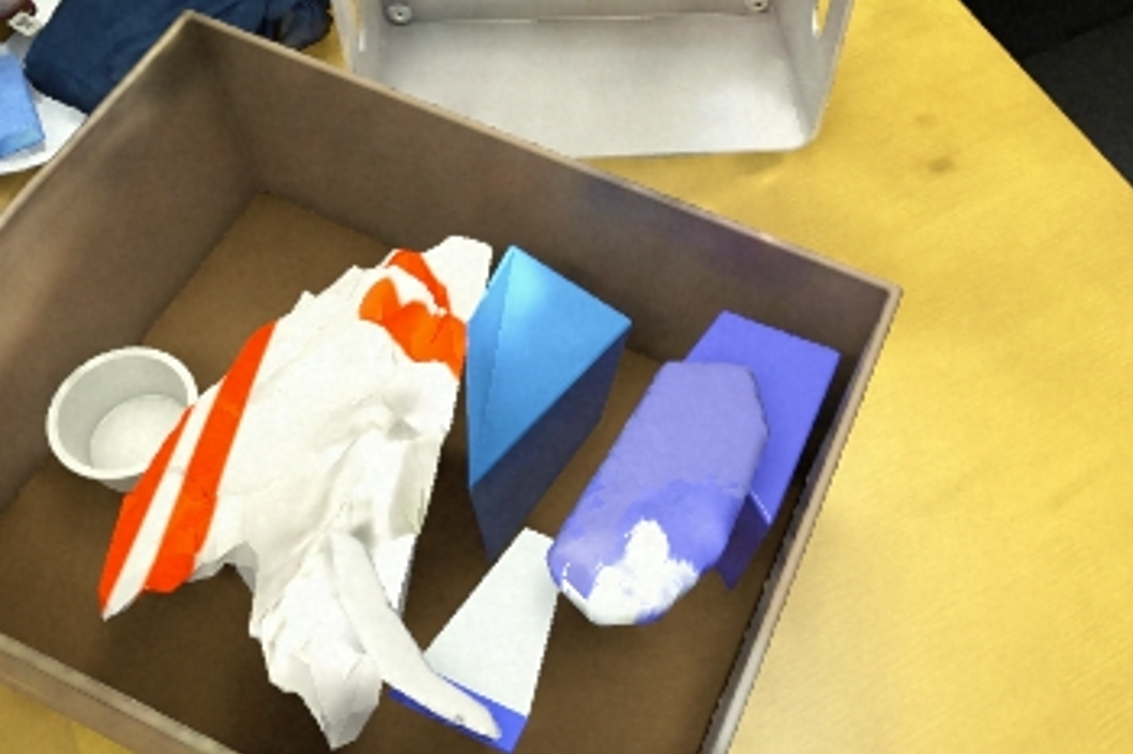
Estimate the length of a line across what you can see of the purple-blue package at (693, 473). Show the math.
Real span: about 9.0 cm
Edges: (623, 430), (773, 523)
Span in pixels = sqrt((773 - 623)^2 + (523 - 430)^2) = 176 px
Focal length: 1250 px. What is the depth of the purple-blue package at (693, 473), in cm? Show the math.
Depth = focal length * real span / span in pixels = 1250 * 9.0 / 176 = 63.9 cm
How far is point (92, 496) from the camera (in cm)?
78.5
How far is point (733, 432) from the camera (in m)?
0.651
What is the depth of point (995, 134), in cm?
111.0
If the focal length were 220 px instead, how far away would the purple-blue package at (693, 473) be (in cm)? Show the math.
Depth = focal length * real span / span in pixels = 220 * 9.0 / 176 = 11.2 cm
